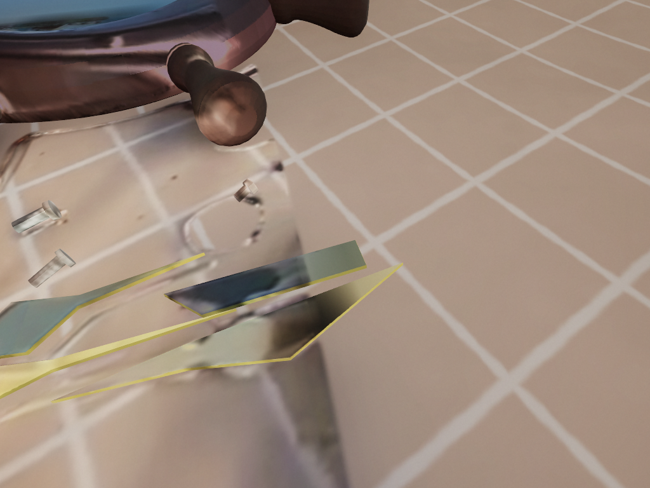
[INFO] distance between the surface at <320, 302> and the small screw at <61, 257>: 8 cm.
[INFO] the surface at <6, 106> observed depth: 15 cm.
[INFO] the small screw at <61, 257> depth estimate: 12 cm.
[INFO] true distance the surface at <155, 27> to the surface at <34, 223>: 9 cm.
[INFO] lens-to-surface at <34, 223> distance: 13 cm.
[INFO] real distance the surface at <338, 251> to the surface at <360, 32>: 14 cm.
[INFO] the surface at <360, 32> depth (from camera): 21 cm.
